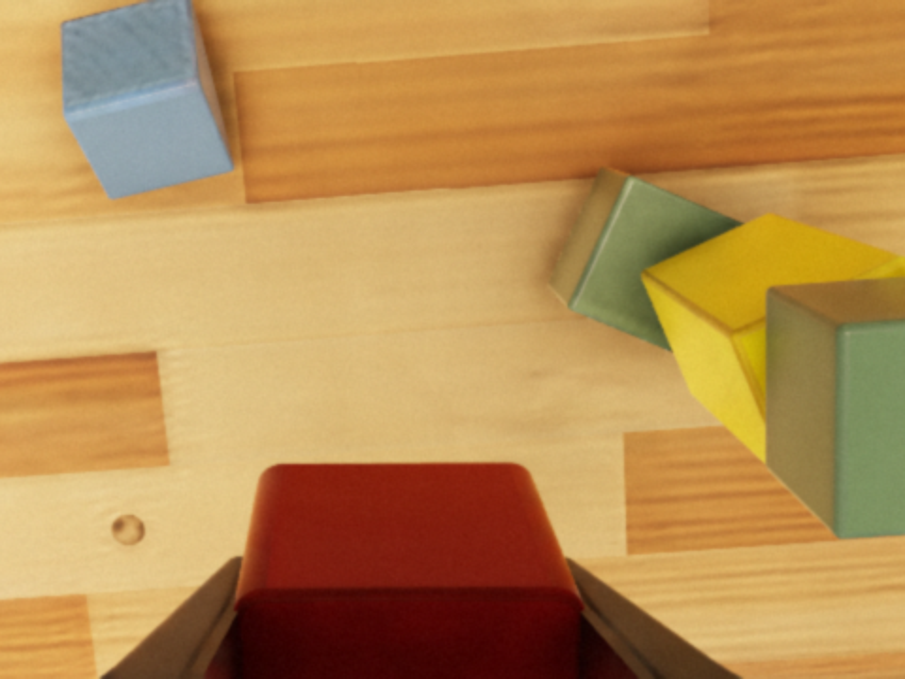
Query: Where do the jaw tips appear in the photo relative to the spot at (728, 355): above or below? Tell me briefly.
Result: In the photo, the jaw tips are below the spot at (728, 355).
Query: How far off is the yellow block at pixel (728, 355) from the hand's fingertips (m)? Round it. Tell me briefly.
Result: Approximately 0.09 meters.
